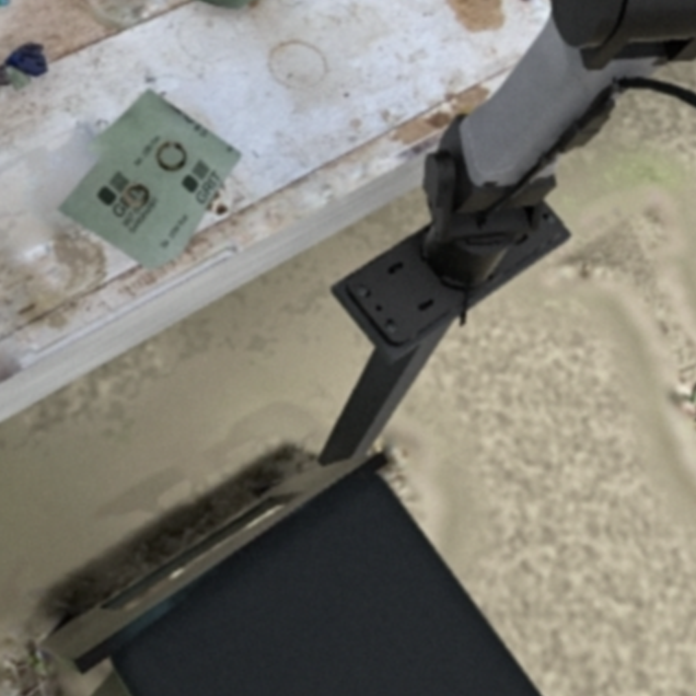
- Say how far the dark stool at pixel x=340, y=616 is from the flat green sandpaper sheet at pixel x=134, y=143. Answer in meters.
- ~0.451m.
- Does the camera see the spot at pixel x=362, y=303 at a greater distance than the spot at pixel x=338, y=449? Answer yes or no.
- No.
- what's the real distance the spot at pixel x=90, y=222 to the spot at pixel x=338, y=449
Answer in meters.
- ~0.602m.
- How far is the dark stool at pixel x=340, y=616 from where the picture was taken, in meters?
- ~0.923m.
- Figure out whether the flat green sandpaper sheet at pixel x=134, y=143 or the spot at pixel x=338, y=443 is nearer the camera.
- The flat green sandpaper sheet at pixel x=134, y=143.
